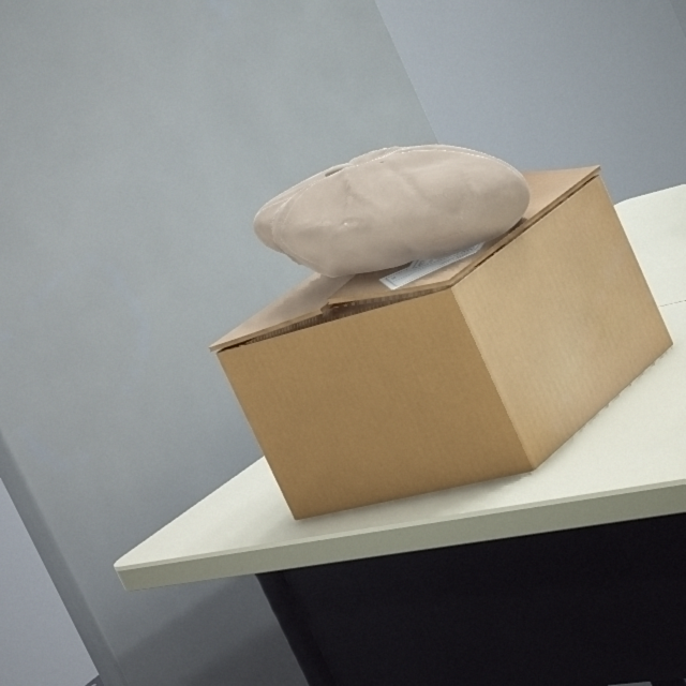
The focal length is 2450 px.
How far away does the beige cap at pixel (391,227) sit from the point where this was shot?
Looking through the camera, the beige cap at pixel (391,227) is about 177 cm away.

Report the depth value at the brown cardboard box at pixel (534,330).
The scene depth at the brown cardboard box at pixel (534,330) is 180 cm.

Roughly how far is pixel (302,370) from the beige cap at pixel (391,227) in the actual scene?
The distance separating pixel (302,370) and the beige cap at pixel (391,227) is roughly 15 cm.

For the log: distance between pixel (429,160) and the brown cardboard box at pixel (534,330)?
From pixel (429,160) to the brown cardboard box at pixel (534,330) it is 15 cm.

depth from camera for pixel (358,366)
Pixel (358,366) appears at a camera distance of 182 cm.

Where along the depth axis is pixel (225,43), counting from the camera?
Along the camera's viewing axis, pixel (225,43) is 232 cm out.

Camera distance of pixel (302,370)?
From where the picture was taken, pixel (302,370) is about 185 cm away.

Ranking pixel (124,408) and pixel (679,546) by distance from the camera, which comes out farther?
As for pixel (124,408) and pixel (679,546), the farther away is pixel (124,408).

